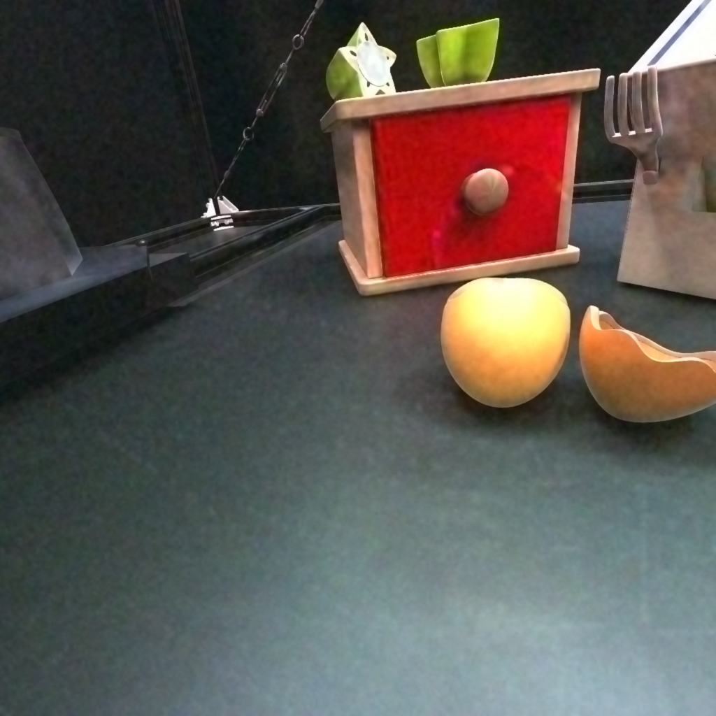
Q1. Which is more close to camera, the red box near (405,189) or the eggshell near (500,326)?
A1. eggshell

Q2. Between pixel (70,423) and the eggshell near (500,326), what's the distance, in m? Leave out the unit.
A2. 0.170

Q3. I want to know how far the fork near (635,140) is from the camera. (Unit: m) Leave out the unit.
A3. 0.188

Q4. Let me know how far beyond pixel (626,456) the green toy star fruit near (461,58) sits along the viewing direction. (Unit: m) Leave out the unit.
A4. 0.122

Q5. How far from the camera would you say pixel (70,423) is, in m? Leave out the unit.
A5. 0.172

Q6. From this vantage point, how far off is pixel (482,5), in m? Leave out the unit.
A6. 0.444

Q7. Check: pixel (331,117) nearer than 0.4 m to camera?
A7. yes

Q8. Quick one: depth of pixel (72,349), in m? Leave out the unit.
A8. 0.212

